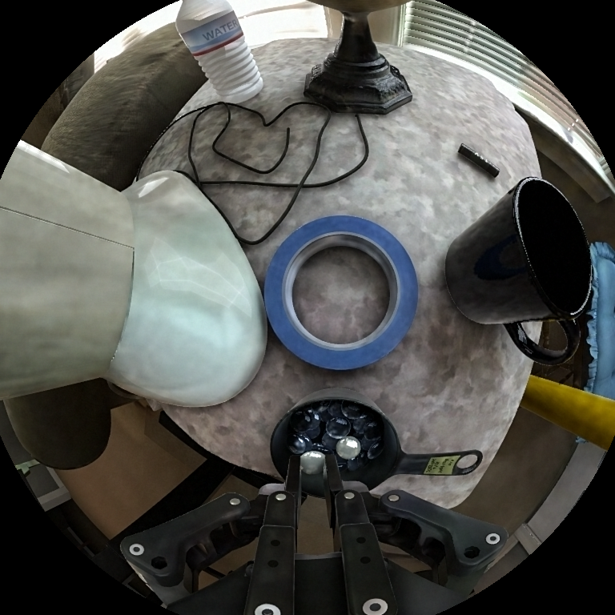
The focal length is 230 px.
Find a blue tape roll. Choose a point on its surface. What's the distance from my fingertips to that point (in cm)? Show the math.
Where the fingertips would meet: pixel (312, 468), depth ≈ 11.6 cm
Blue tape roll: pixel (401, 316), depth ≈ 14.2 cm
Forward = object depth − fingertip depth = 14.2 − 11.6 = 2.6 cm
Right of the fingertips ≈ 5.9 cm
Down from the fingertips ≈ -9.2 cm
Straight-line distance = √(forward² + right² + down²) = √(2.6² + 5.9² + (-9.2)²) = 11.2 cm
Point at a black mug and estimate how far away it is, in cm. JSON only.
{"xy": [539, 247], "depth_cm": 10.6}
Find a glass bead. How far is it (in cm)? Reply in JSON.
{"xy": [307, 465], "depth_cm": 11.0}
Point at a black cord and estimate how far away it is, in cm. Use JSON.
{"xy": [302, 181], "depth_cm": 17.9}
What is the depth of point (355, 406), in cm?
14.8
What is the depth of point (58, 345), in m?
0.071
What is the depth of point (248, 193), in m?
0.193
